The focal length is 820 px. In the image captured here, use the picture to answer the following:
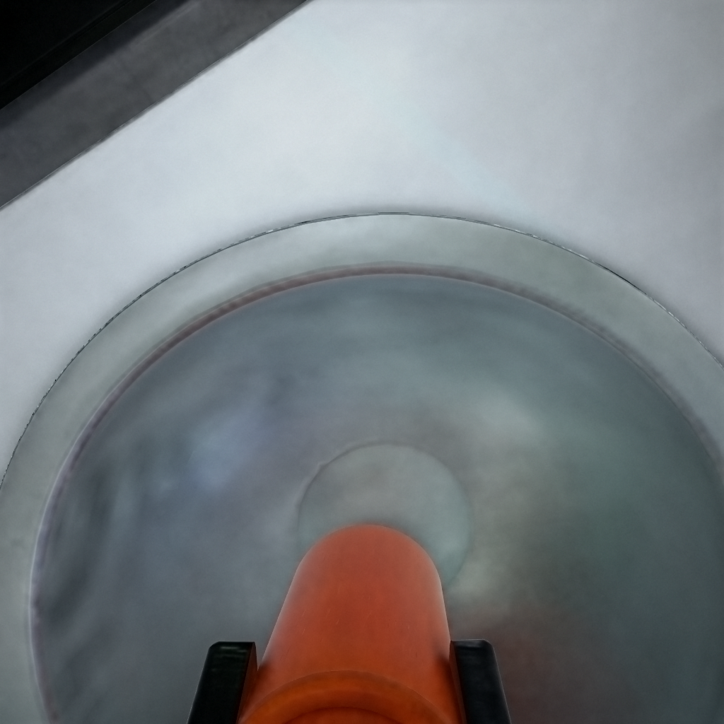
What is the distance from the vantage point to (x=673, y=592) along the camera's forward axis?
189mm

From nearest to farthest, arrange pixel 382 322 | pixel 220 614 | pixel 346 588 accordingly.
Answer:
pixel 346 588 → pixel 382 322 → pixel 220 614

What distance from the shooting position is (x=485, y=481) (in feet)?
0.73

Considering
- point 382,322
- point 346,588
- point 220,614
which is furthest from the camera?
point 220,614

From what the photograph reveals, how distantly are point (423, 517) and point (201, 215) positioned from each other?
110mm

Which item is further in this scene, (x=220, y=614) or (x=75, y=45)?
(x=75, y=45)

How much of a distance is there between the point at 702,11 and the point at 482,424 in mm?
108

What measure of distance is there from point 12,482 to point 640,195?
133 mm

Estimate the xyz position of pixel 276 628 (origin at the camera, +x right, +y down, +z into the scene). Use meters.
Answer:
(-0.015, 0.048, 0.147)

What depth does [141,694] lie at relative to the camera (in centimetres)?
19.4

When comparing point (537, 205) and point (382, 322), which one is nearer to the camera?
point (537, 205)

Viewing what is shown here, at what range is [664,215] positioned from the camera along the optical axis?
15.6 centimetres

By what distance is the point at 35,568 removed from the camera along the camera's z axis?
0.532 ft

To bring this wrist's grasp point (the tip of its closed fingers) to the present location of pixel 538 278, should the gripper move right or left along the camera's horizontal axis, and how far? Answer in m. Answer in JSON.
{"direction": "right", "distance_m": 0.035}

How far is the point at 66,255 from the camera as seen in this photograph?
6.20 inches

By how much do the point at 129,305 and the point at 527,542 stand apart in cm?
12.5

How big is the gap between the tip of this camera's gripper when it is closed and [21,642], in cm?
7.0

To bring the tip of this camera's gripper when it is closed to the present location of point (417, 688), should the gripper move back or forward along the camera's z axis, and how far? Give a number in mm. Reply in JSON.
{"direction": "back", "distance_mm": 26}

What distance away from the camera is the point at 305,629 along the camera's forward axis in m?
0.13

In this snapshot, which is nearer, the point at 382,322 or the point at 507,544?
the point at 382,322

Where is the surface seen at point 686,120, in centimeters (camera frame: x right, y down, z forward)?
(6.1, -4.5, 15.4)

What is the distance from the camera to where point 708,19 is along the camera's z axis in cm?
15.2

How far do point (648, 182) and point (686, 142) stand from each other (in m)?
0.01

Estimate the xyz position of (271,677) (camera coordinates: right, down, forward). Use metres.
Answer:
(-0.013, 0.046, 0.119)

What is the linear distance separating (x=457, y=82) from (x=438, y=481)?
11.2cm

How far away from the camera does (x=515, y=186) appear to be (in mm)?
155

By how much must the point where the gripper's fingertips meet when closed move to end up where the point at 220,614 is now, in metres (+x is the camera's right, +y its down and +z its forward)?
(-0.035, 0.013, 0.078)
